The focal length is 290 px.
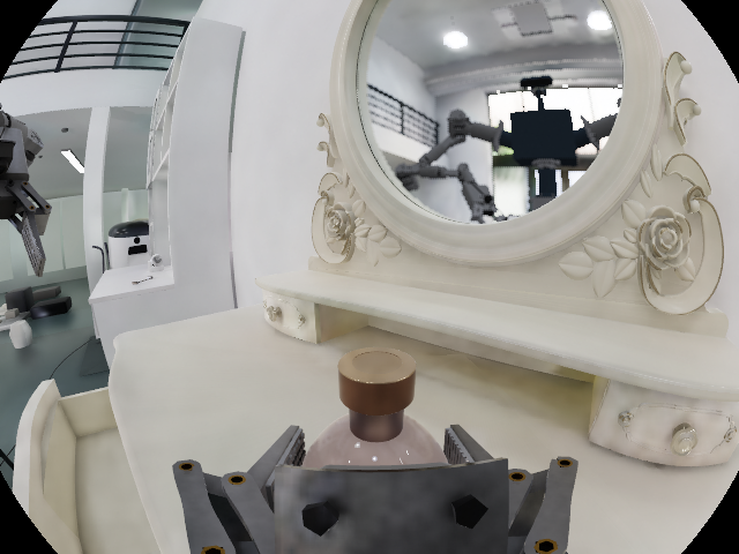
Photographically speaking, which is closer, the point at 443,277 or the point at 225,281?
the point at 443,277

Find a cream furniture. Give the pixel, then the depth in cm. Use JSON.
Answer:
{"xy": [470, 174], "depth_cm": 36.3}

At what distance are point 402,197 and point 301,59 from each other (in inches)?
23.02

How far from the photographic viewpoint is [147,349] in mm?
372

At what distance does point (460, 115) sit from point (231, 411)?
0.473m

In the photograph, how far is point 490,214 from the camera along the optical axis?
1.160 ft

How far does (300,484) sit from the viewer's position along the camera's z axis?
0.084 ft

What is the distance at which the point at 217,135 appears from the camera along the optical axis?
0.946m

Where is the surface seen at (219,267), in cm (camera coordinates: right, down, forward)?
(-60.1, -3.9, 105.0)

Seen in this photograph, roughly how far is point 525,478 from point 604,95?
1.301ft

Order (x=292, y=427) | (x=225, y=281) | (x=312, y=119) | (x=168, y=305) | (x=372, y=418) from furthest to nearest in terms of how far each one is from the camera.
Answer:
1. (x=225, y=281)
2. (x=168, y=305)
3. (x=312, y=119)
4. (x=292, y=427)
5. (x=372, y=418)

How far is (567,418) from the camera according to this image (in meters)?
0.221

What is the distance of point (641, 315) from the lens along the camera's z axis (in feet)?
0.722

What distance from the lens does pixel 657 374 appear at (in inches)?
5.03

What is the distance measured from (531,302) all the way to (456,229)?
0.135m

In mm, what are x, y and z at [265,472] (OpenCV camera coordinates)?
(-38, 71, 83)

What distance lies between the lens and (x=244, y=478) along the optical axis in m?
0.071

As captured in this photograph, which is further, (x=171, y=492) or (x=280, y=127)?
(x=280, y=127)
